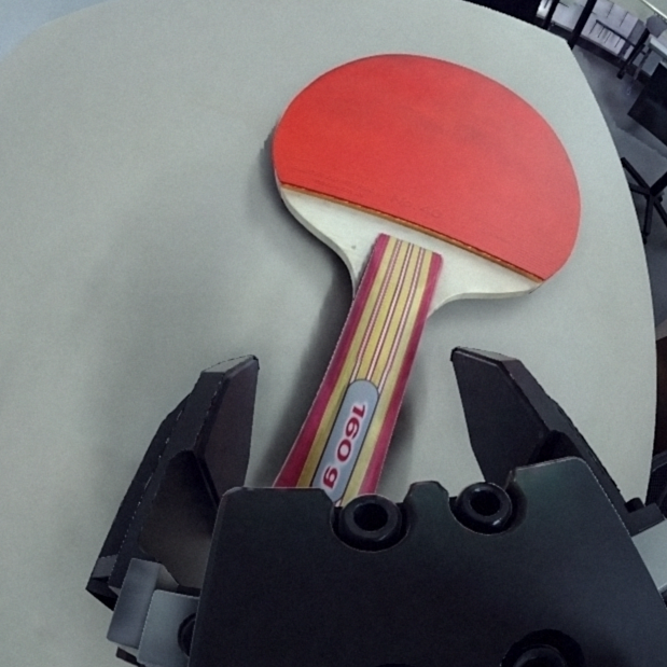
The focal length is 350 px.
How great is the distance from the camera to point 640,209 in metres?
1.169

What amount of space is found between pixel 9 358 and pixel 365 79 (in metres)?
0.230

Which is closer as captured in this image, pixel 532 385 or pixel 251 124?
pixel 532 385

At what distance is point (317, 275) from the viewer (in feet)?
0.435

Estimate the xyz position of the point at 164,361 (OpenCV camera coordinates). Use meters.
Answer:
(-0.063, 0.010, 0.121)

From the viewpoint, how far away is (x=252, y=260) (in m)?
0.134

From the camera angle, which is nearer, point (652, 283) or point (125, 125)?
point (125, 125)

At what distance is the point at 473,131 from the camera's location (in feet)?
0.468

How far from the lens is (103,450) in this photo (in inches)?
4.31

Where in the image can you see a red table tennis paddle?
(480,165)

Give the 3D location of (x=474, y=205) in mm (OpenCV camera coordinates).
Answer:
(56, -51, 126)

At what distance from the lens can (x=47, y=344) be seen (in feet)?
0.397

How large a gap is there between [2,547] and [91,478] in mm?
78

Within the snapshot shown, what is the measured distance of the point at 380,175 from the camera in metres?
0.129

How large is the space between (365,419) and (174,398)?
70 mm

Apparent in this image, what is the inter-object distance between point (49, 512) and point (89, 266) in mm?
111

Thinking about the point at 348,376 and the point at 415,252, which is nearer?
the point at 348,376

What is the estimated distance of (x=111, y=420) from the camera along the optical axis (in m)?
0.113
